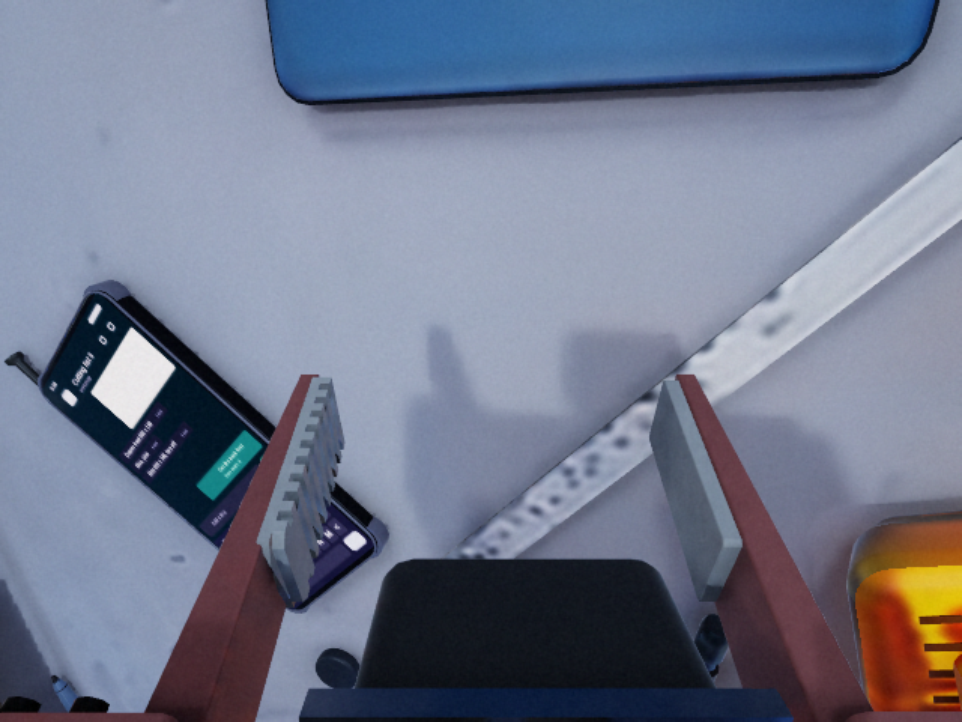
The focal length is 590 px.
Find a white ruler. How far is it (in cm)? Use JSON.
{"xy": [807, 298], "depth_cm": 17.6}
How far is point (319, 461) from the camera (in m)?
0.115
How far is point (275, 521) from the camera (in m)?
0.096
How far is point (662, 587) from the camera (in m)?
0.047
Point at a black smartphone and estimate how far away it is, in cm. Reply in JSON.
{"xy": [116, 364], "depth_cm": 24.9}
